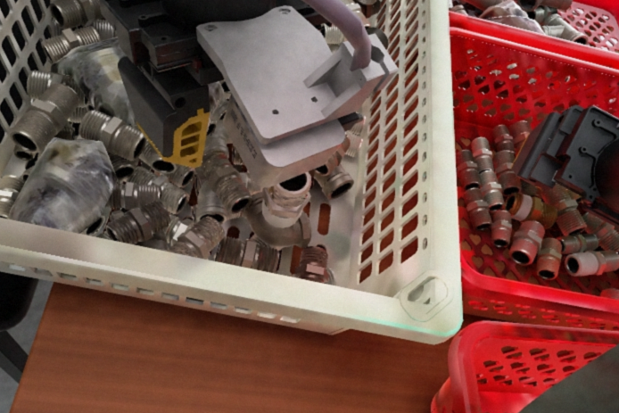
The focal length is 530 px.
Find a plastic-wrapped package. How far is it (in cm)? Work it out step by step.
Position in the image: (80, 169)
Opposite edges: (33, 168), (105, 205)
Size in the image = √((105 − 33)² + (205 − 168)²) = 81 px
True size ≈ 4.7 cm
Distance = focal length × true size ÷ size in the image = 530 × 4.7 ÷ 81 = 30.8 cm
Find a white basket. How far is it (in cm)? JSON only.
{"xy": [424, 283], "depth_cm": 28.9}
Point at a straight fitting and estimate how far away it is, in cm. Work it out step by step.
Position in the image: (217, 160)
Opposite edges: (211, 189), (237, 170)
Size in the image = √((237 − 211)² + (189 − 170)²) = 32 px
True size ≈ 2.1 cm
Distance = focal length × true size ÷ size in the image = 530 × 2.1 ÷ 32 = 34.8 cm
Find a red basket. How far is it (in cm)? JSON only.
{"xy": [481, 344], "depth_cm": 31.3}
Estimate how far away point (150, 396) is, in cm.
33.2
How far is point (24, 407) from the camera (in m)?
0.313
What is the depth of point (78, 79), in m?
0.362
